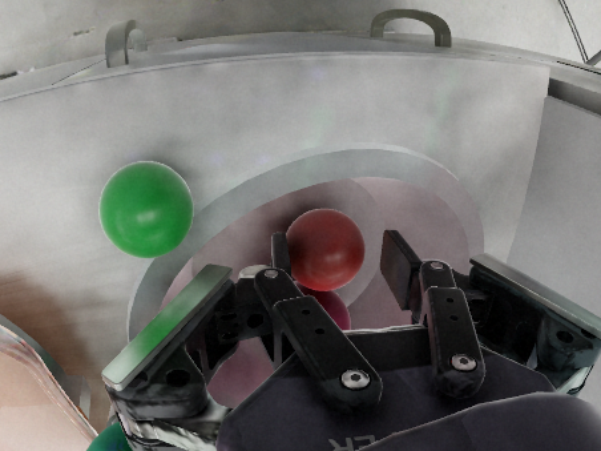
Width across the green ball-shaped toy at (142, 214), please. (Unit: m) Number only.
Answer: 0.026
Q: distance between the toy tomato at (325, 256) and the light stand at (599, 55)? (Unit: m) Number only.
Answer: 0.897
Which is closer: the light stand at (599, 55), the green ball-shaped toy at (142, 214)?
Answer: green ball-shaped toy
